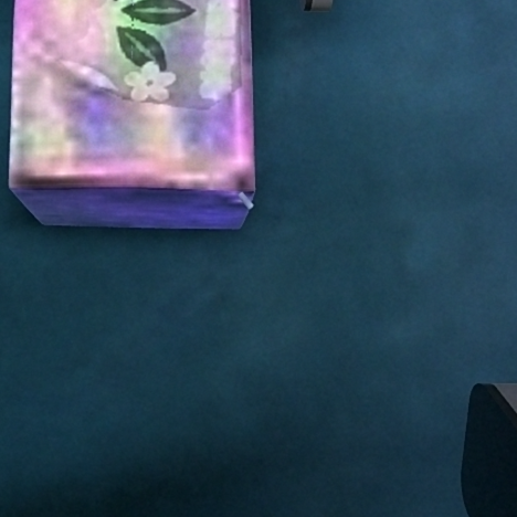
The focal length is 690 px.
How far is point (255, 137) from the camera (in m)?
0.19
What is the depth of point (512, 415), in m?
0.09
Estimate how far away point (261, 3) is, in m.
0.20
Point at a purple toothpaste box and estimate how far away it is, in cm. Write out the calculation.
Position in the image: (128, 11)
Opposite edges: (12, 67), (251, 67)
Apparent span = 251 - 12 = 239 px
Real span ~ 5.4 cm
Distance = focal length * real span / apparent span = 690 * 5.4 / 239 = 15.6 cm
